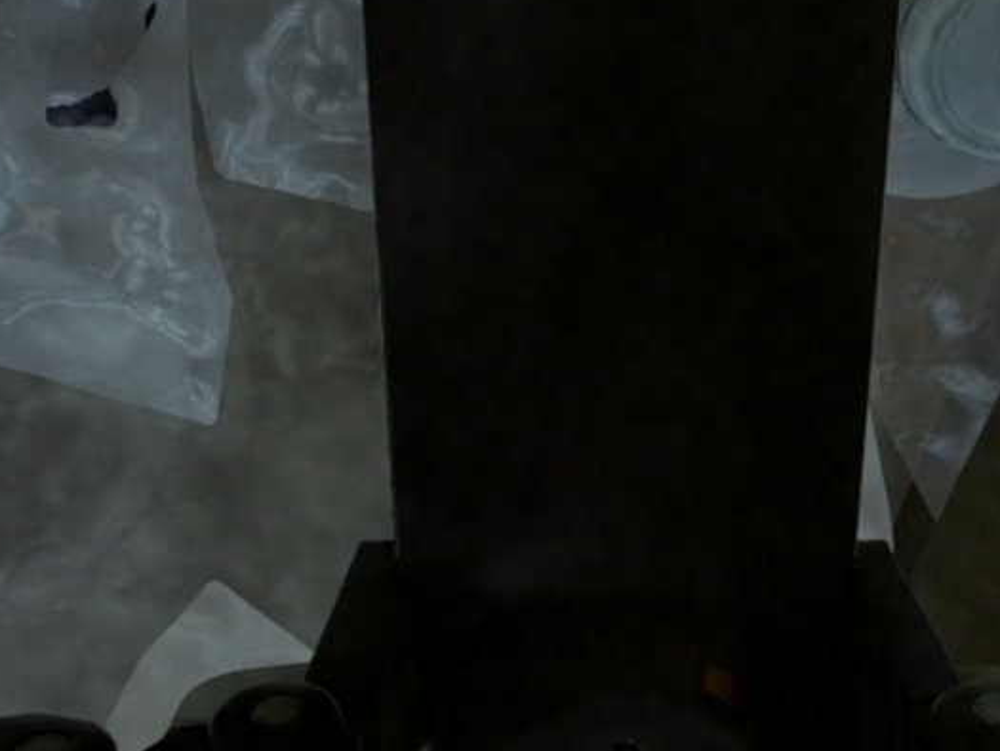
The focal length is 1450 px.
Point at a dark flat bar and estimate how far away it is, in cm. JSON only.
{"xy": [620, 86], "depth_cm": 13.1}
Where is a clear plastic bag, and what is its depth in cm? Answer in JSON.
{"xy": [2, 174], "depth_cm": 35.0}
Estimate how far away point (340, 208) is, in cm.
40.8
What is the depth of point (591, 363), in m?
0.14
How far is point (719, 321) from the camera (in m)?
0.14
